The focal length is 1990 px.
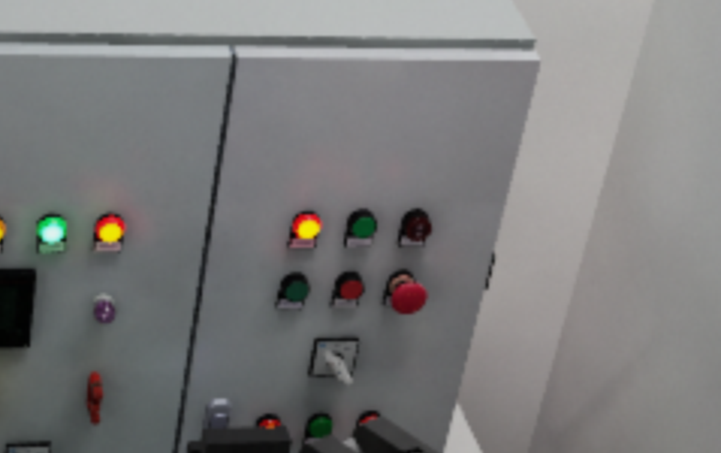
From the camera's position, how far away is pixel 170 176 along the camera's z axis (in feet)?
6.551

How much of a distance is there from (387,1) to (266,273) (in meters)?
0.312

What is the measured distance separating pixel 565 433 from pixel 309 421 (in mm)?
768

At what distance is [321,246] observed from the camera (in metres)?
2.097

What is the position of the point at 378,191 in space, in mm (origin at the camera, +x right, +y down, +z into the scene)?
(19, -36, 2074)

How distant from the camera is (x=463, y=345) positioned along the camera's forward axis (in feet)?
7.319

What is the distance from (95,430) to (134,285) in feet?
0.654

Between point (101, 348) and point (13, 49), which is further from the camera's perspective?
point (101, 348)

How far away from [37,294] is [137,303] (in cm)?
10.7

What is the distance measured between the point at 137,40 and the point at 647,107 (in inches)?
36.52

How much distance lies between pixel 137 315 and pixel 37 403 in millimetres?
151

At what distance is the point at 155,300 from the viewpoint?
82.09 inches

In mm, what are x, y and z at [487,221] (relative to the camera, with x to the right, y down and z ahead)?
(135, -5, 2134)

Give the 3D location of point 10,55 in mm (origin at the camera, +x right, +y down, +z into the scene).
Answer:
(-331, -161, 1869)

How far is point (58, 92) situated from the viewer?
190.6 cm

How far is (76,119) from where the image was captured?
1.929 meters

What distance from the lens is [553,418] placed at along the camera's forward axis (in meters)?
2.948

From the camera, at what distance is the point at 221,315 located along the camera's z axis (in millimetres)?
2119

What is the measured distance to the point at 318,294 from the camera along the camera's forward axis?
213.5 centimetres
